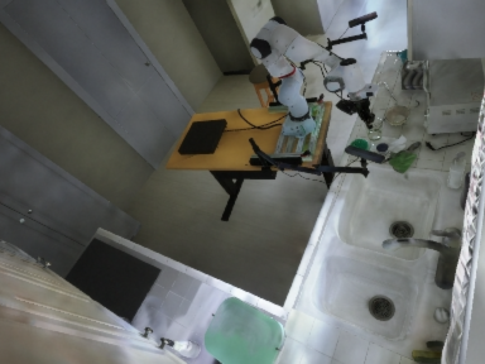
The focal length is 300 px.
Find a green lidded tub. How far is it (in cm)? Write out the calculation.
Position in the image: (226, 338)
Opposite edges: (210, 321), (281, 356)
Size in pixels = √((281 - 210)² + (356 - 321)²) = 79 px
Actual size ≈ 31.5 cm
Depth = focal length × actual size / size in pixels = 300 × 31.5 / 79 = 119.6 cm
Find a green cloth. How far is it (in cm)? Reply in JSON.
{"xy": [397, 162], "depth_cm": 154.1}
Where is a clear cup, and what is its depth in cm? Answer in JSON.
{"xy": [377, 125], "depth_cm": 148.0}
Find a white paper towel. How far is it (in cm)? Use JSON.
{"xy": [393, 144], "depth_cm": 156.2}
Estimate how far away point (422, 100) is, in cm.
171.2
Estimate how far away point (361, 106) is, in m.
1.39
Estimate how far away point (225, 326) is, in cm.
115.2
